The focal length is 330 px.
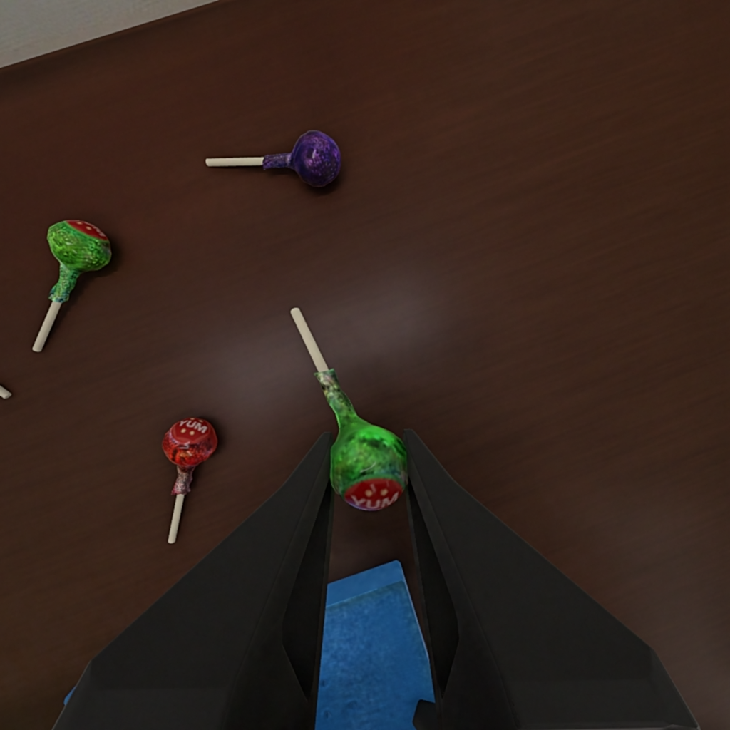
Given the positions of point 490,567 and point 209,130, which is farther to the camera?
point 209,130

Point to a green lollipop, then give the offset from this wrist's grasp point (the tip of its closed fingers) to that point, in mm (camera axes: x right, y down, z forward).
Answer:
[379, 457], offset (3, -1, -19)

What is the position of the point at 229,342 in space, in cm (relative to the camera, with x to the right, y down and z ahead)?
(-8.1, -1.3, 19.5)

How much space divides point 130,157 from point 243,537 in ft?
0.76

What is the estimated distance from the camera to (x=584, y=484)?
206 millimetres

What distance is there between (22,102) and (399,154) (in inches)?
8.60

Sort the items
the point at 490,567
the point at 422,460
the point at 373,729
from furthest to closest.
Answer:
the point at 373,729 → the point at 422,460 → the point at 490,567

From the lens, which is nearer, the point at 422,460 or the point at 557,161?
the point at 422,460

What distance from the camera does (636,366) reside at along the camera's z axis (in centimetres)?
20.6

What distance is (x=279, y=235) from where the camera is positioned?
19.5 cm

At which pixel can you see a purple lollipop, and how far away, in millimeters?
(319, 155), 170 millimeters

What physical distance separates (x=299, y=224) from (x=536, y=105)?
16.2 cm

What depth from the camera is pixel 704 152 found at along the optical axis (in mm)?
204

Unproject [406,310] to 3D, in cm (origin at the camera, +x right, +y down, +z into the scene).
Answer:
(2.5, -3.3, 19.9)

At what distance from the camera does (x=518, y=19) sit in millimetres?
198

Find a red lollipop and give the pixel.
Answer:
(188, 444)

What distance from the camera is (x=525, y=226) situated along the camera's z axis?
201mm

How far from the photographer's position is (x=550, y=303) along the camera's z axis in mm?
202

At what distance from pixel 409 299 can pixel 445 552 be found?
0.522 feet

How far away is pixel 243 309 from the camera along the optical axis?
0.20 meters
